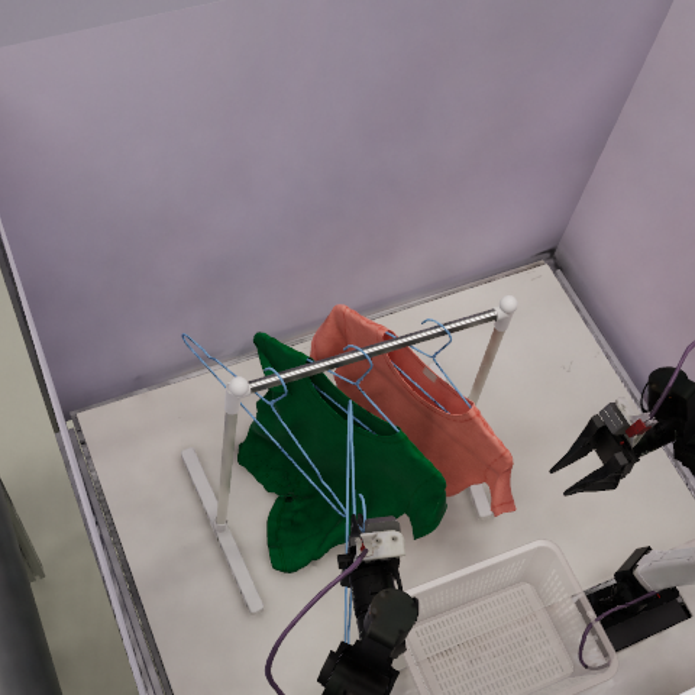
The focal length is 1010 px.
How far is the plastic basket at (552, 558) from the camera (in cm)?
185.3
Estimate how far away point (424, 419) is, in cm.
184.9
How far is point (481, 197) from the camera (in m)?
2.060
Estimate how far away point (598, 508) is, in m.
2.053
